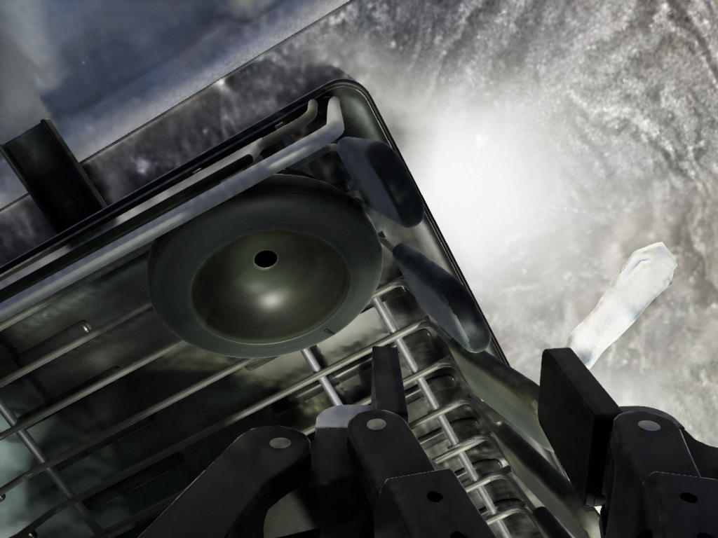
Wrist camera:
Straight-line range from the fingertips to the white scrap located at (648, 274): two hundred twenty-nine millimetres.
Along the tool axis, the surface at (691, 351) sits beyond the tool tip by one hundred ninety millimetres.
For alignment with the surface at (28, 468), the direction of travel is left.
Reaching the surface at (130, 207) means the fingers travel one hundred forty-three millimetres left, fifteen millimetres up and one hundred seventy-two millimetres forward.
